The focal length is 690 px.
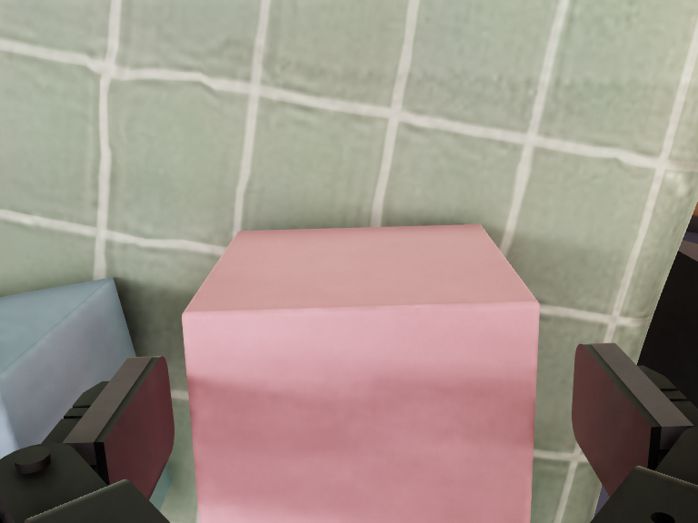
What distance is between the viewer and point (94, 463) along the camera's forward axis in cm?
11.0

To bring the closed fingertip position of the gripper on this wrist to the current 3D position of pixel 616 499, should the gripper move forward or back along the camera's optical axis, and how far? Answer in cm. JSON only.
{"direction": "back", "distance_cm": 7.2}

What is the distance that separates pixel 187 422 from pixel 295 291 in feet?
0.31

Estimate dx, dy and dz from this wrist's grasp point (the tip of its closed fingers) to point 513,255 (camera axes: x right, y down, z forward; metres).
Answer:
(0.043, -0.028, 0.048)

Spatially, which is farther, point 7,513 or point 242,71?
point 242,71

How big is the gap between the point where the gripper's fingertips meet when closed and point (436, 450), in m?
0.02

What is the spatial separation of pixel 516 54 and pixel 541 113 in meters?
0.02

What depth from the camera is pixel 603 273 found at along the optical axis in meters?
0.20

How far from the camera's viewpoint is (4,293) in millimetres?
206

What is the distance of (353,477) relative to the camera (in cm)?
14.1

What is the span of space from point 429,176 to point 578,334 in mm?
66

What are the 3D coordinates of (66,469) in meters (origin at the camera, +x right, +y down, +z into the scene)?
(-0.041, 0.030, 0.099)

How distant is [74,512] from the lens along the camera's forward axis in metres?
0.08

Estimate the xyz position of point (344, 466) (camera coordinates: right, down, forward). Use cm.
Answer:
(-0.1, 4.2, 14.1)

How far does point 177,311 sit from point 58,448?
10.3 cm

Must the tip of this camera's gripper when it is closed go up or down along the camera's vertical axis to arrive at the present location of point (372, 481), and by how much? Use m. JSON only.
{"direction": "down", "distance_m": 0.019}

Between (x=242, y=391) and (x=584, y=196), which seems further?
(x=584, y=196)

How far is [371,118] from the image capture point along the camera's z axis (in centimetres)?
19.0

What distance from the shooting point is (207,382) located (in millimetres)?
136

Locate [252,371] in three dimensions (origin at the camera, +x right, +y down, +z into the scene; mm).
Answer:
(-19, 22, 135)

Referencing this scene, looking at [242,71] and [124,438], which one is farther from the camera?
[242,71]

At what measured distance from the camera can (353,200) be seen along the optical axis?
0.20 metres

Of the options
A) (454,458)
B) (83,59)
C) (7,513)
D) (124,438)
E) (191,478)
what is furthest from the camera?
(191,478)

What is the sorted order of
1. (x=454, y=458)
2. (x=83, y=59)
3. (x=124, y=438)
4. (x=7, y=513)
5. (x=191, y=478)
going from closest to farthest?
(x=7, y=513) → (x=124, y=438) → (x=454, y=458) → (x=83, y=59) → (x=191, y=478)

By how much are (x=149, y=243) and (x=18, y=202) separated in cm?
3.8

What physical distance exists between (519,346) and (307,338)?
0.04 meters

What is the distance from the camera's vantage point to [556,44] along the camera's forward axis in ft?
0.61
